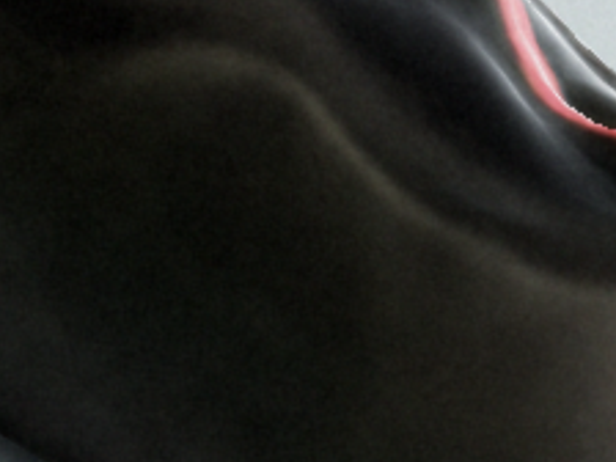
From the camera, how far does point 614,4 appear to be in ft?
2.495

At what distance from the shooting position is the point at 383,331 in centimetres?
53.6

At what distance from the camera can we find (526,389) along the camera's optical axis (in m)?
0.540

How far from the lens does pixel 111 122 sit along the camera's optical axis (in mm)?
542

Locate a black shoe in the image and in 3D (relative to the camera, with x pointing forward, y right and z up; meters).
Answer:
(471, 290), at (0.540, 0.017, -0.006)

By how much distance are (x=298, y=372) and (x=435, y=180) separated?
1.04 inches

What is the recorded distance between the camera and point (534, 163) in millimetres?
556

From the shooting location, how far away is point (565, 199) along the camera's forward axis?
553mm

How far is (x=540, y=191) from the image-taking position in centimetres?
55.2

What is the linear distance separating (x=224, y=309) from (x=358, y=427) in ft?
0.060

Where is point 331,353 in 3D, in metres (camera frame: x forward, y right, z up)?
(0.535, 0.002, -0.013)

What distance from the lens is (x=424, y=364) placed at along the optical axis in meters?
0.537

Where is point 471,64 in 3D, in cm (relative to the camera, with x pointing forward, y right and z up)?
(56.1, 1.8, 1.8)
